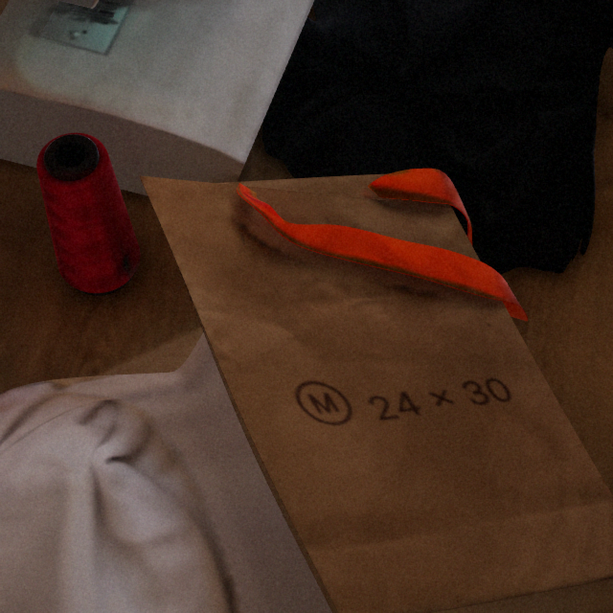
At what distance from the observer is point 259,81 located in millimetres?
932

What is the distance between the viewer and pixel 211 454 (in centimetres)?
76.1

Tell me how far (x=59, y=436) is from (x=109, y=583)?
94 millimetres

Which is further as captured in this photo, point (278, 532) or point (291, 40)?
point (291, 40)

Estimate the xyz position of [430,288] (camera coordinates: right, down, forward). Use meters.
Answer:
(0.068, -0.010, 0.830)

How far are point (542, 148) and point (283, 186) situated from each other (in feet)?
0.620

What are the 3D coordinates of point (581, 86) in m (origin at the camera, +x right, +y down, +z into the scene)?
(0.175, -0.139, 0.957)

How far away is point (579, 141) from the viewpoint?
0.939 metres

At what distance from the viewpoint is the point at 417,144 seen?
37.20 inches

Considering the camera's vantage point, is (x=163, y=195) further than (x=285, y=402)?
Yes

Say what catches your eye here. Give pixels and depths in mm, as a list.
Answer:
- red thread cone [95, 199]: 862 mm
- brown paper bag [352, 428]: 743 mm

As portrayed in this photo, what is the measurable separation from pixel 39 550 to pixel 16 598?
0.024m

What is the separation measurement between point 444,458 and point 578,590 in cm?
9.1

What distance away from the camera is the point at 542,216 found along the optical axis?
0.918 metres

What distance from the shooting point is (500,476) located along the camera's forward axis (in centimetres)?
76.1

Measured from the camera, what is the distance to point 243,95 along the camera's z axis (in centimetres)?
92.5

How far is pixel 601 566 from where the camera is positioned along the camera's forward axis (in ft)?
2.455

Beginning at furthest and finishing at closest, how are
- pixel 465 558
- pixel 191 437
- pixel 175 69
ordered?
pixel 175 69, pixel 191 437, pixel 465 558
